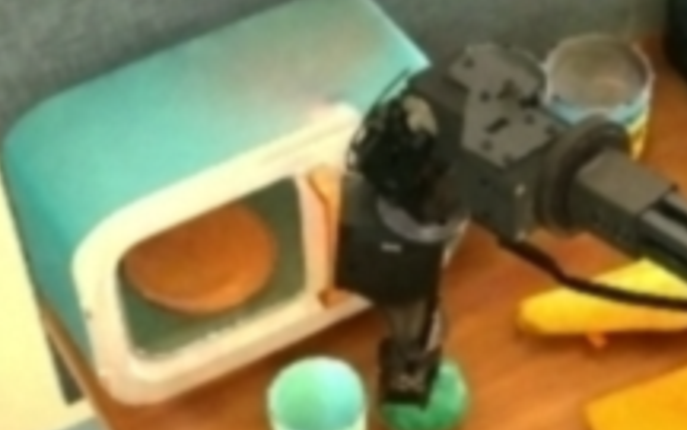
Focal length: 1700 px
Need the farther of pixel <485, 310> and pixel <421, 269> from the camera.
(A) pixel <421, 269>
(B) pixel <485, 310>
(B) pixel <485, 310>

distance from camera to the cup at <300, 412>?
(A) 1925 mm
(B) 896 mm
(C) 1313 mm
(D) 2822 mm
(B) 896 mm

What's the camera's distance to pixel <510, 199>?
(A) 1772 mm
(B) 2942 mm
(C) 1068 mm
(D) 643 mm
(D) 643 mm

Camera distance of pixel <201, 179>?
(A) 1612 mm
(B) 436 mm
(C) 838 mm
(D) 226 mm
(C) 838 mm

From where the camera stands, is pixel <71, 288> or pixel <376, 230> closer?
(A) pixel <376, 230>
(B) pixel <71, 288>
(A) pixel <376, 230>

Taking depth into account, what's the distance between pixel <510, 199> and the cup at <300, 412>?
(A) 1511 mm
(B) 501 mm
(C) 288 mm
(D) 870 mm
(C) 288 mm

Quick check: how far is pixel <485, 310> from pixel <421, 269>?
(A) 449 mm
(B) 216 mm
(B) 216 mm

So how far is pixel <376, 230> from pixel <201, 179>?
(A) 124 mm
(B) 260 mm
(A) 124 mm

